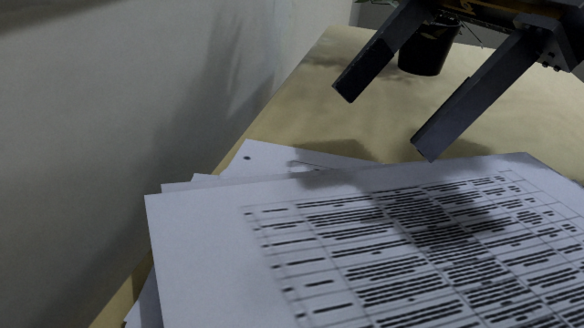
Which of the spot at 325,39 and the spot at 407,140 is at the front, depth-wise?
spot at 407,140
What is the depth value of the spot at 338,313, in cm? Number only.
21.0
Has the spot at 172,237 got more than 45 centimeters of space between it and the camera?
Nope.
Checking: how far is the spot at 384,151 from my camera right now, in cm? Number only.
41.7
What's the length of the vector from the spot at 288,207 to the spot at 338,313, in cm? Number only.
8.8
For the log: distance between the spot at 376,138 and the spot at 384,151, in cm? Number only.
2.9
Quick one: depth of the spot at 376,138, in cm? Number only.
44.2
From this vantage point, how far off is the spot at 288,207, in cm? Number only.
28.2
